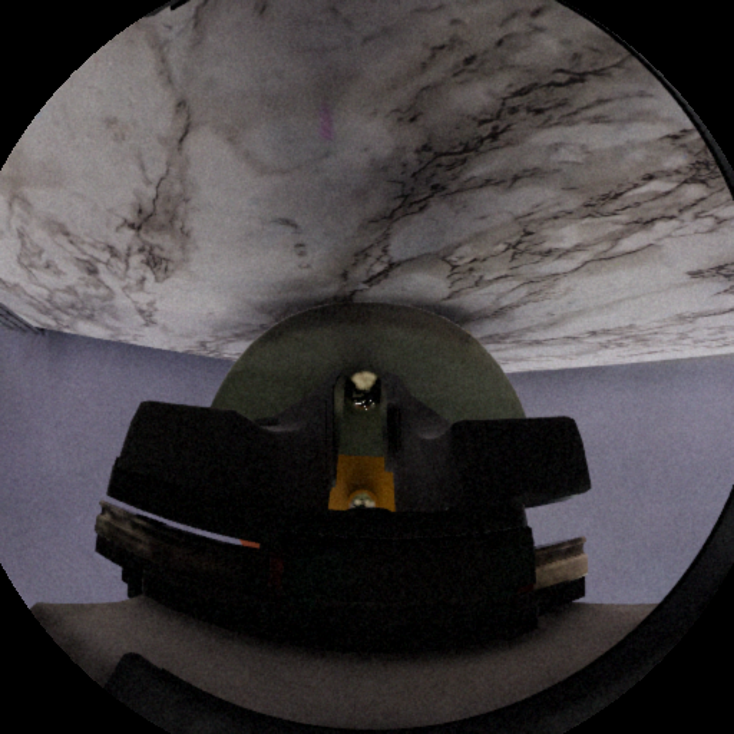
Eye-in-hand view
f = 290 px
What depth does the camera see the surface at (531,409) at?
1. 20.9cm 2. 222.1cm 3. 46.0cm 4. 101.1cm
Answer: 3
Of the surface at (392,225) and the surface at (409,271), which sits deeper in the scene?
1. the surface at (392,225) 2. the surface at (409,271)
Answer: 2
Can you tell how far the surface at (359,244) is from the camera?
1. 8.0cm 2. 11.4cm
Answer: 2
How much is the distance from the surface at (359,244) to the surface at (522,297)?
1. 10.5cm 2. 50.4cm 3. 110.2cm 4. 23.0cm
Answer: 1
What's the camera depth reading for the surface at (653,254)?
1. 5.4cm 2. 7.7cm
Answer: 2
